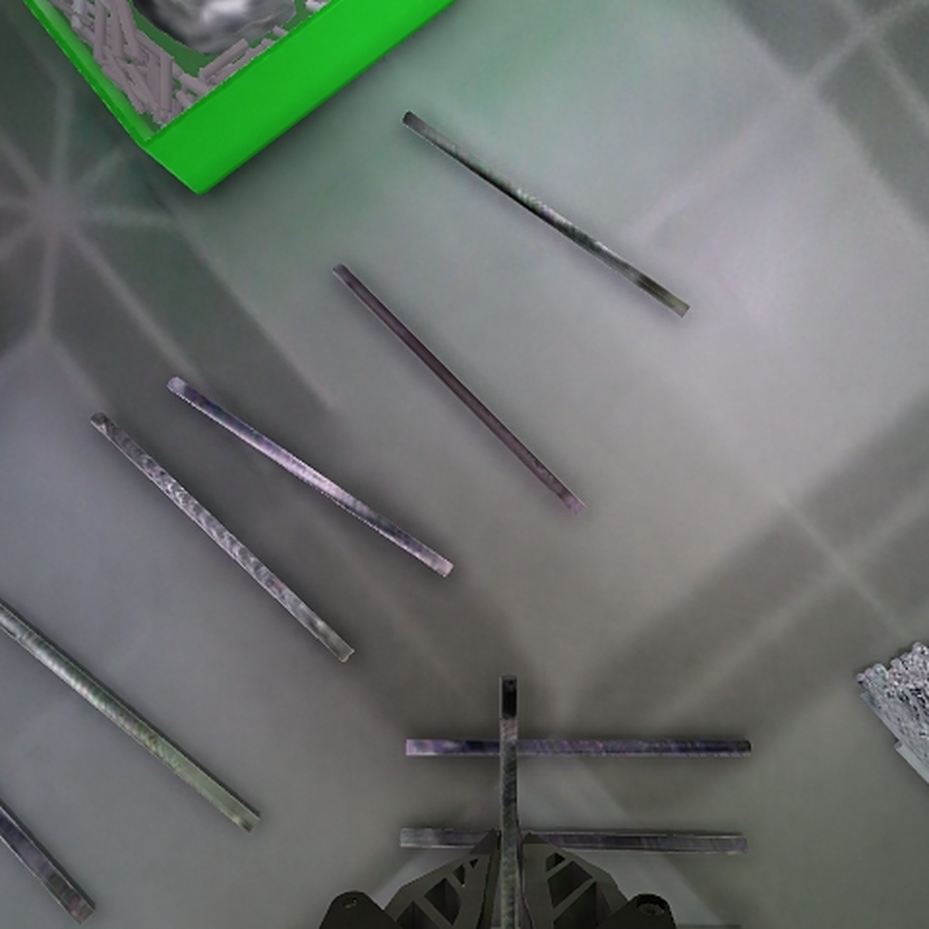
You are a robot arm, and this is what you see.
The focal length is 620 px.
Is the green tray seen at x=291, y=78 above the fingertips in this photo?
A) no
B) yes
B

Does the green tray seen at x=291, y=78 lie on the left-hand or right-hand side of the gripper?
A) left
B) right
A

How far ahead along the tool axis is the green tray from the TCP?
6 millimetres

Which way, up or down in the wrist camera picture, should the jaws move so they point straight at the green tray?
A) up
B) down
A

